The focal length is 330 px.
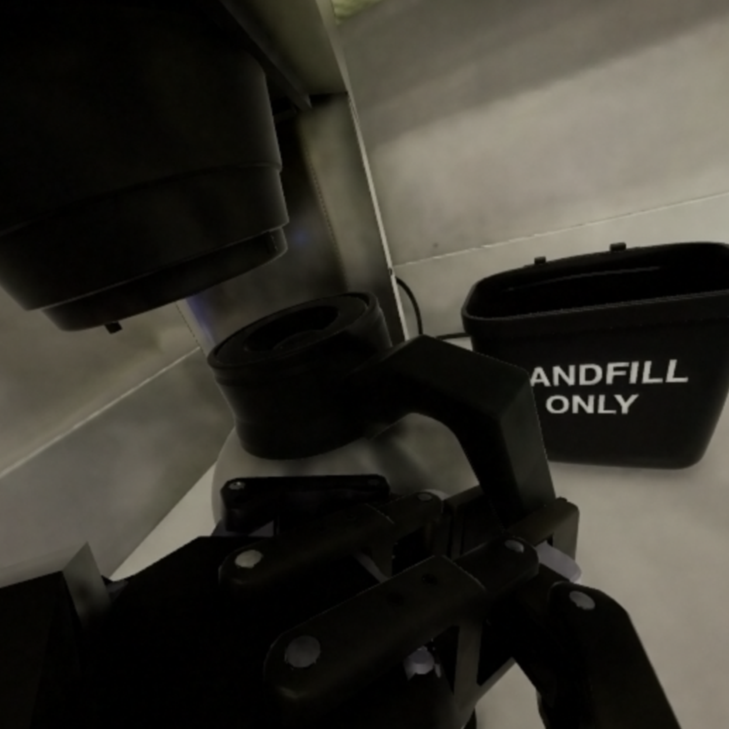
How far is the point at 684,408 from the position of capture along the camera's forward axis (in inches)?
9.32

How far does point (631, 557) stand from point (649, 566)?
1.0cm

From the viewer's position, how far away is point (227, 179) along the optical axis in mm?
132

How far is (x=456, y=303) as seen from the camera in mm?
596

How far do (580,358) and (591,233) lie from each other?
0.345 metres

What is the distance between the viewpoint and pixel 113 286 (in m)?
0.127

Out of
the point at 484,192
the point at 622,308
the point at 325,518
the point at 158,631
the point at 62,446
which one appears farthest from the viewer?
the point at 484,192

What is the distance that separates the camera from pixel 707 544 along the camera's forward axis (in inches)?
8.72

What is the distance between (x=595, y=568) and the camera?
0.744ft

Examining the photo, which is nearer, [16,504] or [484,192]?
[16,504]

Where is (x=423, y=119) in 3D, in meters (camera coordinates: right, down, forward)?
(0.086, -0.347, 0.495)

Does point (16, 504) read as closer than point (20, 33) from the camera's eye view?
No

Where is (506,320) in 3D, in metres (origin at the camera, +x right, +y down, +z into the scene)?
(0.106, -0.031, 0.247)

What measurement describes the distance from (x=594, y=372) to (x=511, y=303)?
0.433 feet

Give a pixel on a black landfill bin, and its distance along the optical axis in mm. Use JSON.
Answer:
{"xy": [602, 330], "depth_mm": 231}

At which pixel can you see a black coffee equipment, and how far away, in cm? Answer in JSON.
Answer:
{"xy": [51, 114], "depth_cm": 9.8}

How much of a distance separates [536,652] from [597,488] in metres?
0.278

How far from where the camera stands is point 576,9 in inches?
15.83

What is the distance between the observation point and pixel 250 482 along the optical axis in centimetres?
11.3
